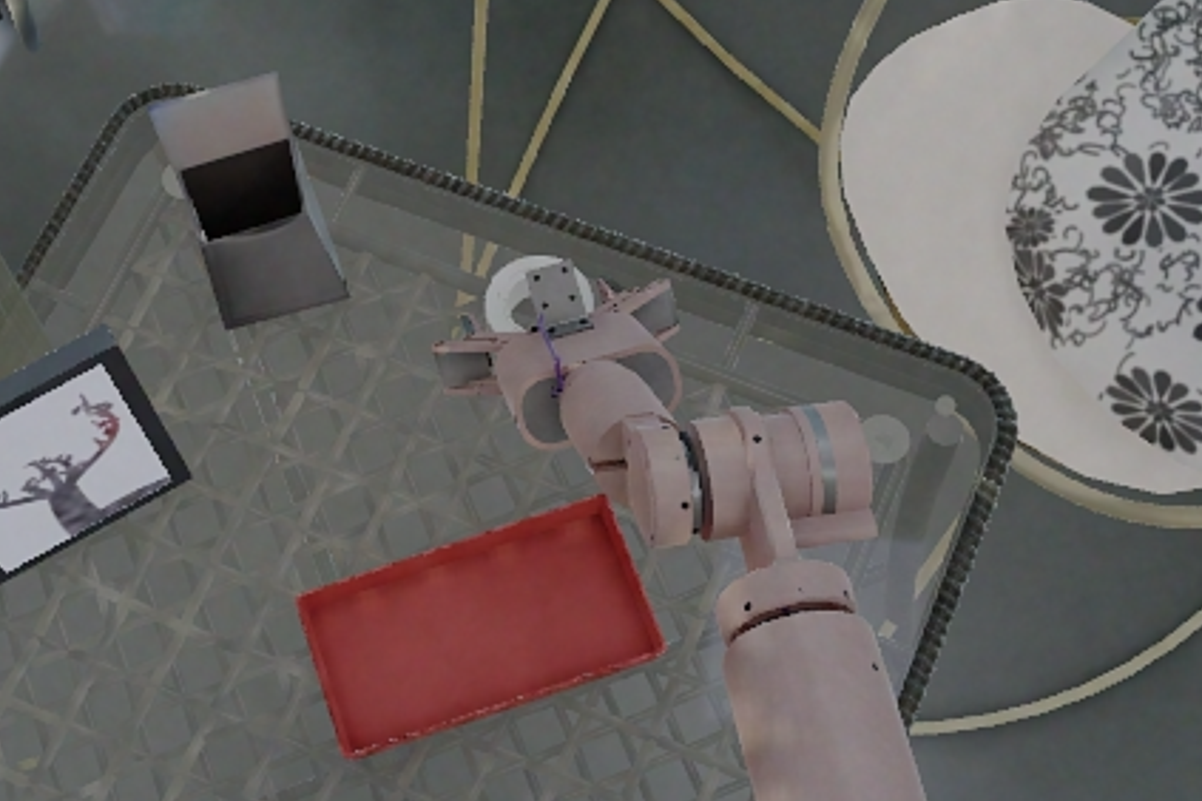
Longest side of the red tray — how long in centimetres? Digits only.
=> 20
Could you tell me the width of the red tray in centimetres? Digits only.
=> 11
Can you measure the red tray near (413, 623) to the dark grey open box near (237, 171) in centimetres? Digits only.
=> 30
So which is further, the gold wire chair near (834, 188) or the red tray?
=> gold wire chair
